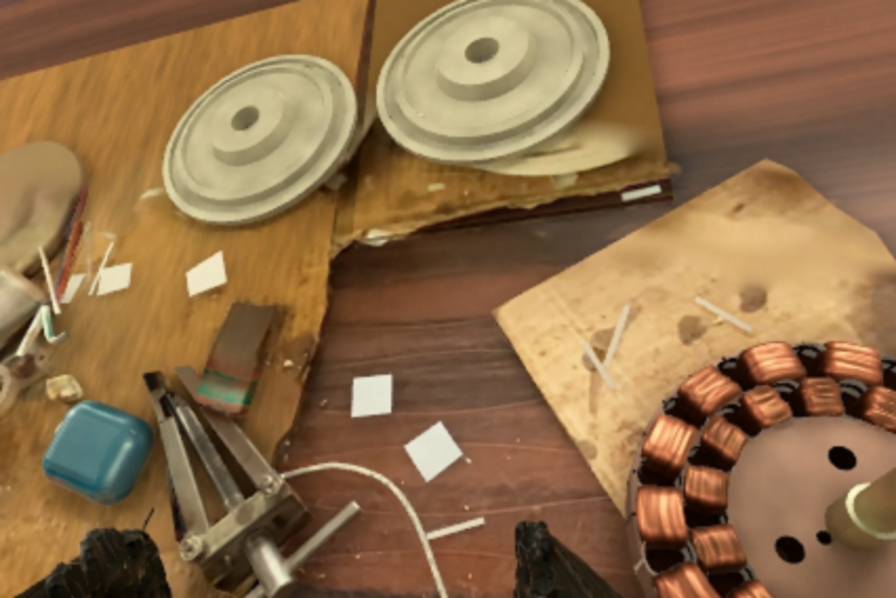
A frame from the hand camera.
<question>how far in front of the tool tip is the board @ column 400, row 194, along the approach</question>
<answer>0.294 meters</answer>
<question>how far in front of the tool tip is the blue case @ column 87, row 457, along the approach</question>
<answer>0.199 meters</answer>
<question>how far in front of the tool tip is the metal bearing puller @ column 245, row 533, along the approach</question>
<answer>0.150 meters</answer>
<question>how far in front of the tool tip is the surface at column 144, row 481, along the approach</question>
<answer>0.200 meters</answer>
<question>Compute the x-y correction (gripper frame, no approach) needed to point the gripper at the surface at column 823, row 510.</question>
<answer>right by 0.146 meters, down by 0.079 meters</answer>
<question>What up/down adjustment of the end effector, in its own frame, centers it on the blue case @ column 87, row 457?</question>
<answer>down by 0.131 meters</answer>
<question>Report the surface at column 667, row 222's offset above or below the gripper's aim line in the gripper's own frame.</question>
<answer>down by 0.021 meters</answer>
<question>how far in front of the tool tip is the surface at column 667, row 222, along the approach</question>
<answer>0.233 meters</answer>
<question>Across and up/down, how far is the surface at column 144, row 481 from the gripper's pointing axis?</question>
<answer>left by 0.119 meters, down by 0.146 meters</answer>
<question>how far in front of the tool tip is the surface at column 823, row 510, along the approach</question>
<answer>0.102 meters</answer>
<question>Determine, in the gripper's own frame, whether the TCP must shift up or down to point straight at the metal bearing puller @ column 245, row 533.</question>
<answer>down</answer>
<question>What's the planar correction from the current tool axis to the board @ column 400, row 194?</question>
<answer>right by 0.011 meters, down by 0.023 meters</answer>
